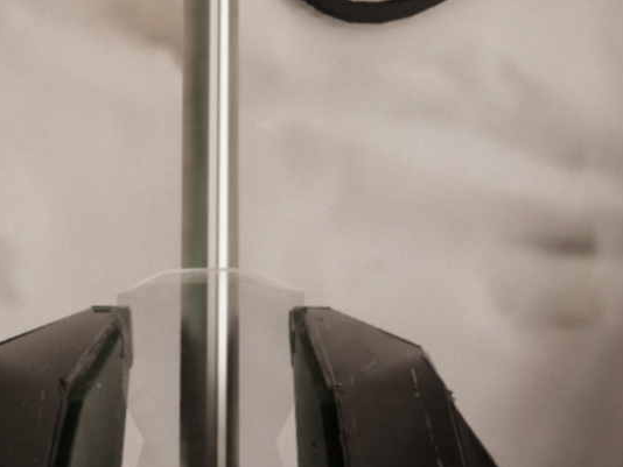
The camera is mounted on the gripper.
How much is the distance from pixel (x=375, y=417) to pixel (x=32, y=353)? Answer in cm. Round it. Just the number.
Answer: 3
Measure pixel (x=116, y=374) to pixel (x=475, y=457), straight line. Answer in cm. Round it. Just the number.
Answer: 3
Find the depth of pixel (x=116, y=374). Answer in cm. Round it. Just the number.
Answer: 10
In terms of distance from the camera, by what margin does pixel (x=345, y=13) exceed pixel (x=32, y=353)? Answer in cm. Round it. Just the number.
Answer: 9
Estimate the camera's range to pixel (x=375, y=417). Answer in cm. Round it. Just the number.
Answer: 8
